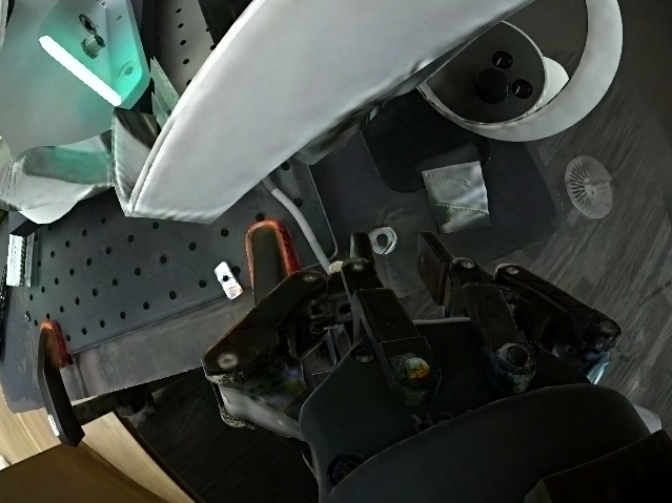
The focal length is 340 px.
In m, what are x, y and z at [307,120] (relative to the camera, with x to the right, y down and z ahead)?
(-0.005, -0.025, 0.061)

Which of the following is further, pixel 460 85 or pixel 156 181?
pixel 460 85

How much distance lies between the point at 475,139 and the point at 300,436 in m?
0.208

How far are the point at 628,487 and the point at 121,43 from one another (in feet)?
1.038

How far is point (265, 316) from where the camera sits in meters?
0.100

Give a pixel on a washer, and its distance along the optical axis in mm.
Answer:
[381,250], 207 mm

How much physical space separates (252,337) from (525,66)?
0.166m

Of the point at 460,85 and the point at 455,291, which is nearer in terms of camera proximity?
the point at 455,291

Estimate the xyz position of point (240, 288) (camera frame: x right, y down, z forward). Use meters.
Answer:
(-0.059, 0.022, 0.200)

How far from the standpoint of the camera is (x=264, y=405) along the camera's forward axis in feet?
0.251

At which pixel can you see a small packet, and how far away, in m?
[450,200], 0.204 m

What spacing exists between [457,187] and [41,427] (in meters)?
0.749

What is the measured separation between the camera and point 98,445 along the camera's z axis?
0.374 m

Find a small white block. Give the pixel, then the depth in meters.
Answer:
(231,292), 0.198 meters

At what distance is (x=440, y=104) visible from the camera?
0.443 ft

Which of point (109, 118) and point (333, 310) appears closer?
point (333, 310)

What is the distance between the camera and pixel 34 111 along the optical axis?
0.124m

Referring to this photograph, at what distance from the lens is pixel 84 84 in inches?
5.72

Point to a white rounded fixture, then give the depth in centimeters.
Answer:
[524, 106], 12.9 centimeters

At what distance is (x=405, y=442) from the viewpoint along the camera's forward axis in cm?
4.3

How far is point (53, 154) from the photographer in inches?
4.96
